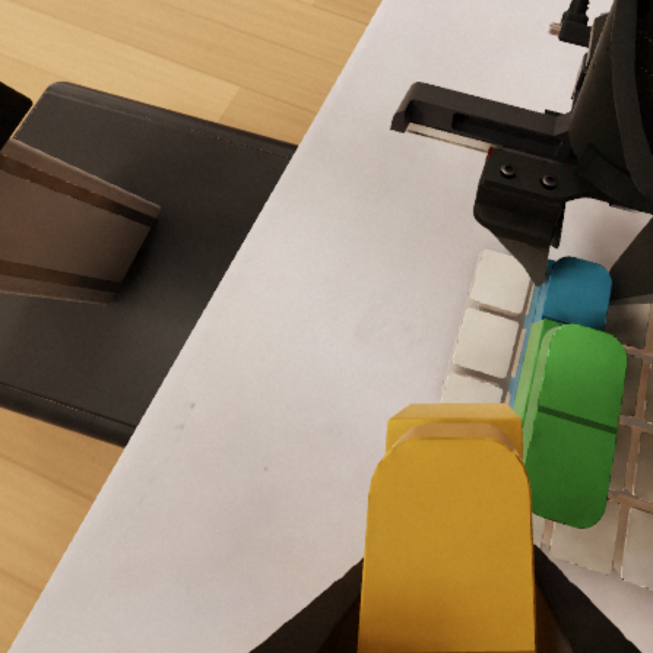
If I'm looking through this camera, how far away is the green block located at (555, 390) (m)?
0.150m
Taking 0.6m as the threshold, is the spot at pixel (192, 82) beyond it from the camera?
yep
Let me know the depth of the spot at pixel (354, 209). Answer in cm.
27.6cm
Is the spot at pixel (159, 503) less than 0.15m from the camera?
nope
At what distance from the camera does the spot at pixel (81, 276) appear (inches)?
31.6in
